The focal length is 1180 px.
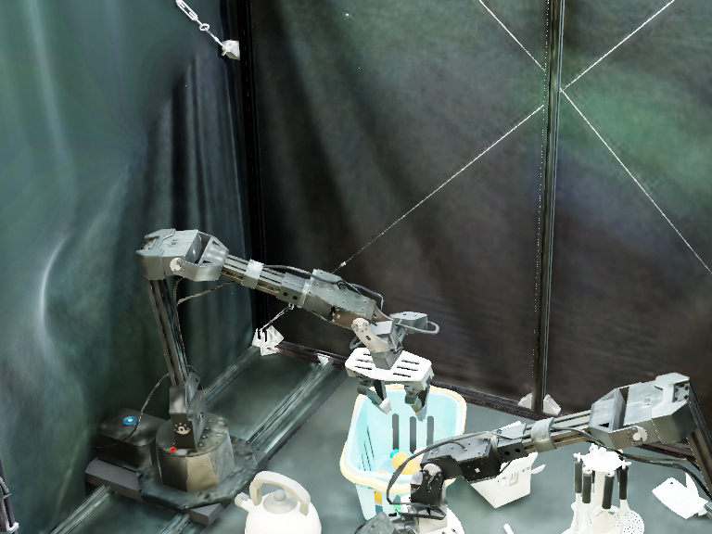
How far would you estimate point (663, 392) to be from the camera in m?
1.50

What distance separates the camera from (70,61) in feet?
5.89

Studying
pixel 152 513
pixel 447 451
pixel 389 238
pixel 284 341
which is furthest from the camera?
pixel 284 341

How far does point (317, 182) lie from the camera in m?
2.21

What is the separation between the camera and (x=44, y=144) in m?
1.77

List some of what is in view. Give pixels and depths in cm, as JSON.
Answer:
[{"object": "toy ladle", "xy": [586, 499], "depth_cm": 178.4}, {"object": "toy kettle lid", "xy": [275, 505], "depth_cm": 189.3}, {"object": "toy cleaver", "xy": [688, 502], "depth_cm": 195.7}, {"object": "hanging kitchen utensil", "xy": [609, 523], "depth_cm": 179.4}]

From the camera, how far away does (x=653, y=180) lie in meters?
1.89

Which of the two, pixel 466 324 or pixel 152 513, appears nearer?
pixel 152 513

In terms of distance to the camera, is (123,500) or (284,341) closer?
(123,500)

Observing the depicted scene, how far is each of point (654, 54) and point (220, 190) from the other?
2.740 feet

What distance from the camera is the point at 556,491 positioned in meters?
2.02

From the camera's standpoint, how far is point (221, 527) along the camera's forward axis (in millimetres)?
1968

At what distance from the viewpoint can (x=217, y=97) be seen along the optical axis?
2.14m

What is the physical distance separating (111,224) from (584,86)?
32.29 inches

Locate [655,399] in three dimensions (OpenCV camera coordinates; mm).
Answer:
(382, 168, 1505)

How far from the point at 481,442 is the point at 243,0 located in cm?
91.2

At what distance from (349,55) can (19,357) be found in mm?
755

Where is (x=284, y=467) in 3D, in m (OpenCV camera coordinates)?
(-0.127, 0.356, 2.099)
